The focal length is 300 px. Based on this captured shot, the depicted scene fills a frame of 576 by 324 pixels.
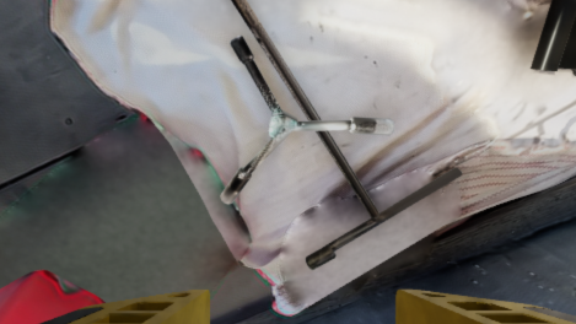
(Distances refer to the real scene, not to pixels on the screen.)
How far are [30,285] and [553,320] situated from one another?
43.1 cm

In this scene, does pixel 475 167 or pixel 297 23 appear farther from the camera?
pixel 475 167

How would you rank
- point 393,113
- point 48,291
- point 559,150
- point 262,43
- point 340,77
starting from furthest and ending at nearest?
point 559,150 → point 48,291 → point 393,113 → point 340,77 → point 262,43

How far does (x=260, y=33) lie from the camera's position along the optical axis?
0.835 feet

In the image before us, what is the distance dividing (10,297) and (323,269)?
1.116ft

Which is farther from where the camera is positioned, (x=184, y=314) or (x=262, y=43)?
(x=262, y=43)

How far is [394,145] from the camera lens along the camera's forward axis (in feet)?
1.103

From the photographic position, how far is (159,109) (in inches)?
11.06

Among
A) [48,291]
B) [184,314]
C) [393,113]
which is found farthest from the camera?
[48,291]

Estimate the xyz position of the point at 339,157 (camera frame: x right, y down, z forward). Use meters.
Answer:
(0.053, -0.008, 0.320)

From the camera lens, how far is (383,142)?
33.3 cm

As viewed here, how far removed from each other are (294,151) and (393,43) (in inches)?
5.78

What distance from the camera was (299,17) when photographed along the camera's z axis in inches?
10.25

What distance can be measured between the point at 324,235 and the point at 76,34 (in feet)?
1.081

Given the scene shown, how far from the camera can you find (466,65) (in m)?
0.308

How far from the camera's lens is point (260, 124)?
0.305 meters

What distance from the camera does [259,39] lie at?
25.7 centimetres

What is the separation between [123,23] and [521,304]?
302 mm

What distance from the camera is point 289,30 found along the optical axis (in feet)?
0.864

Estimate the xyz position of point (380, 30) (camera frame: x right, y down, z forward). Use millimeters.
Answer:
(88, -130, 280)

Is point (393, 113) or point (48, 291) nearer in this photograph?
point (393, 113)

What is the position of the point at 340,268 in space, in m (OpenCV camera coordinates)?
(0.065, 0.129, 0.404)

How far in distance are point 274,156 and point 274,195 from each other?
47 mm
